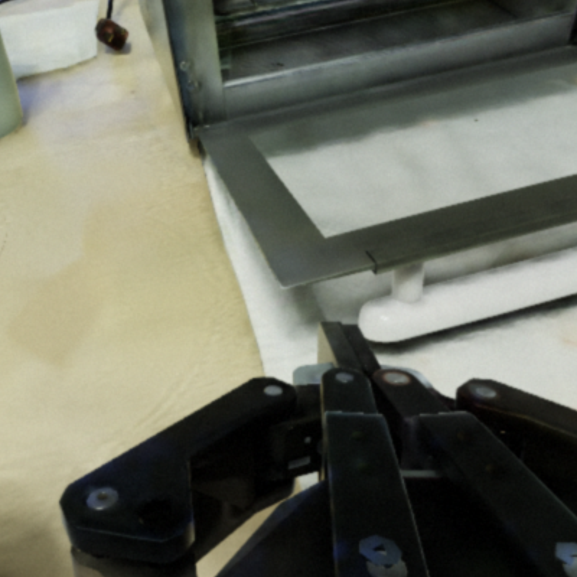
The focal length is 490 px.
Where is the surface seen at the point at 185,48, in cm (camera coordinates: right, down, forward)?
(-6.4, -14.4, 28.8)

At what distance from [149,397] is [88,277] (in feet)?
0.29

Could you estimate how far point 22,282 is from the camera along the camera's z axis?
0.27 metres

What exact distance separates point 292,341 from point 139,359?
3.00 inches

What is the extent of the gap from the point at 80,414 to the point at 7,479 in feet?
0.13

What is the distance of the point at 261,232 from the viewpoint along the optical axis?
8.65 inches

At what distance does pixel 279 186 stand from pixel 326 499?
0.19 m

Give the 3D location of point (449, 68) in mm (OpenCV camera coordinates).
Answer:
(107, -154, 364)

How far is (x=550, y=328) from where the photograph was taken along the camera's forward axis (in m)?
0.26

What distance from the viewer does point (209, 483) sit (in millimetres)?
98

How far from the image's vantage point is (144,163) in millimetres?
339

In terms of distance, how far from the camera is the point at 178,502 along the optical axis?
8.0 cm

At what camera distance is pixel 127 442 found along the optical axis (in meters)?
0.21

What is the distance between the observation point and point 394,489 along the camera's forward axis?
0.266ft

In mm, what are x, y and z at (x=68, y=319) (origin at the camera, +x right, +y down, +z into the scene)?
(-121, 17, 252)

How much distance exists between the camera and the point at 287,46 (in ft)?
1.28
